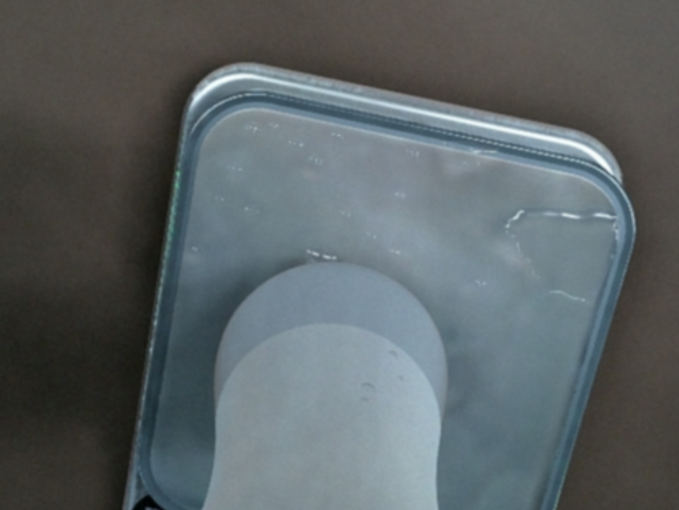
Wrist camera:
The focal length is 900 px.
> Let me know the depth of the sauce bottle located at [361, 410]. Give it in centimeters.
About 19.2 centimeters from the camera.
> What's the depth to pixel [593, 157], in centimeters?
28.4 centimeters or so.
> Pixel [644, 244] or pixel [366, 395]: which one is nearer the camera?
Looks like pixel [366, 395].
